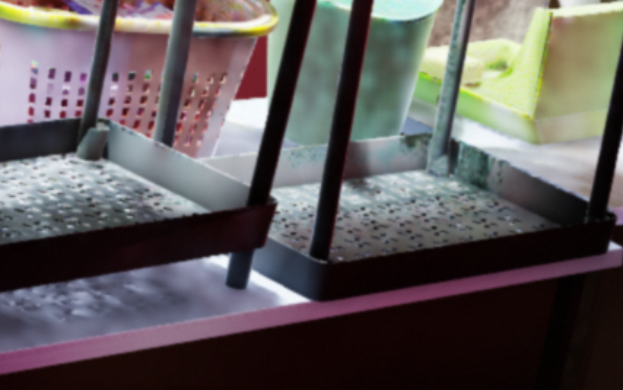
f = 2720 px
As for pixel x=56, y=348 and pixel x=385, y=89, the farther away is pixel x=385, y=89.
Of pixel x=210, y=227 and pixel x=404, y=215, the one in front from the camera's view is pixel x=210, y=227.
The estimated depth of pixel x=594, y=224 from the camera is 7.1ft.
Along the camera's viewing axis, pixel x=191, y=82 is 7.1ft out.
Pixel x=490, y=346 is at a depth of 7.1ft.
